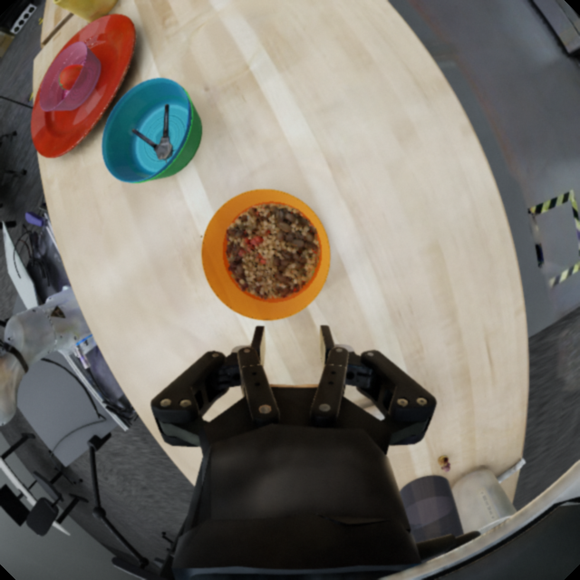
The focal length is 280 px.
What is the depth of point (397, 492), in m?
0.06
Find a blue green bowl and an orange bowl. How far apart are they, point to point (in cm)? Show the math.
Blue green bowl: at (134, 153), depth ≈ 27.0 cm
Orange bowl: at (246, 302), depth ≈ 27.5 cm
Difference across the image ≈ 23.0 cm
Depth difference = 27.5 - 27.0 = 0.5 cm
Distance = √(difference across the image² + depth difference²) = √(23.0² + 0.5²) = 23.0 cm
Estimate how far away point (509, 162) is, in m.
0.99
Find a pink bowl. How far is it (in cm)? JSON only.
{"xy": [48, 101], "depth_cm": 24.1}
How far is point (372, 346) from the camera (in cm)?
29.4
